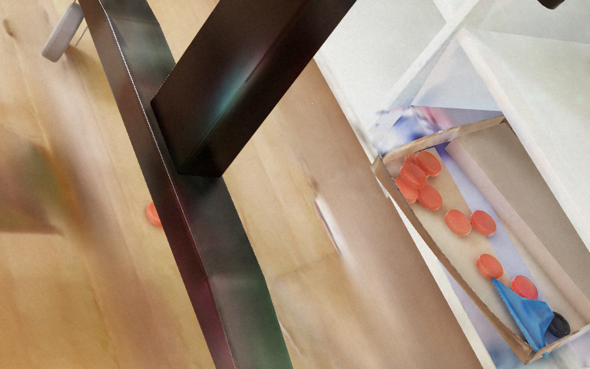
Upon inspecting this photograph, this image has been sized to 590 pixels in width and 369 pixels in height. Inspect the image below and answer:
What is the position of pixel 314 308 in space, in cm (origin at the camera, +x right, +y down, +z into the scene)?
(2.3, 14.6, 153.1)

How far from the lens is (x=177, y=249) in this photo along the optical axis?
1.31 m

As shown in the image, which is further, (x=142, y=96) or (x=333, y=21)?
(x=142, y=96)

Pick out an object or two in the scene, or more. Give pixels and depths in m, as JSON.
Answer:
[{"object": "red token", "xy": [433, 198], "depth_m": 1.429}]

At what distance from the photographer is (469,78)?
1.59 meters

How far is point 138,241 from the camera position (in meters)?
1.45

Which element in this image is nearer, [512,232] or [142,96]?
[142,96]

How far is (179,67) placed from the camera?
1341mm

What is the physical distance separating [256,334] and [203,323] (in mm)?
52

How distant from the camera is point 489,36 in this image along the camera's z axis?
1.51m

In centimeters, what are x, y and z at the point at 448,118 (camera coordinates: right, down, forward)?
(18.5, -7.9, 156.7)

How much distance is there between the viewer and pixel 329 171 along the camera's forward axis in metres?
1.73

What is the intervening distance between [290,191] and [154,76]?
304 millimetres

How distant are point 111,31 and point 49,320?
1.093 ft

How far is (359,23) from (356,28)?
1.7cm

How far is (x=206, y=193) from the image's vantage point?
52.74 inches

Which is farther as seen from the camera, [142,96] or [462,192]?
[462,192]

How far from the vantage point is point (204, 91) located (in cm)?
130.2
